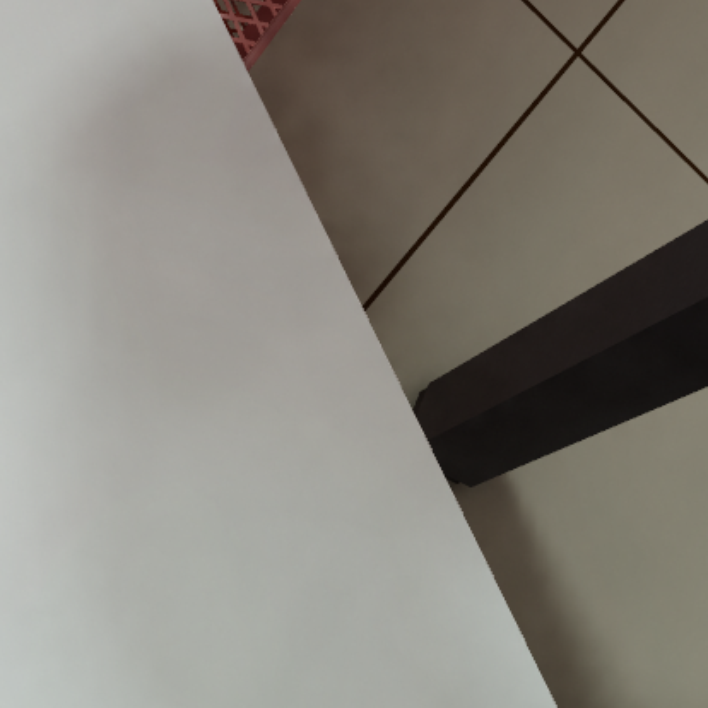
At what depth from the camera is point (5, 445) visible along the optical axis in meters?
0.29

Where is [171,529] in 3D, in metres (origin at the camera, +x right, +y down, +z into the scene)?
(-0.030, 0.029, 0.300)

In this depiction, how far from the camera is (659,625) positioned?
129.8 centimetres

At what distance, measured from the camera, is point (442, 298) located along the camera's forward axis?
4.263 ft

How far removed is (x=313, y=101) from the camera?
4.268 ft

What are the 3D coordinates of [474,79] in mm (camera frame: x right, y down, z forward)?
(90, -204, 1352)

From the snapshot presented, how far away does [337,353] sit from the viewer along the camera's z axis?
0.32 metres

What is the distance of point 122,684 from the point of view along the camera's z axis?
0.955 feet

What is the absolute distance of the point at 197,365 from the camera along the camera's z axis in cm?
30.9

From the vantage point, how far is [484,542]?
126.5 centimetres

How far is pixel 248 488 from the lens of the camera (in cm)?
30.7

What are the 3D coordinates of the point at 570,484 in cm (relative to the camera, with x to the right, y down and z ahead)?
(15.8, 9.5, 130.0)
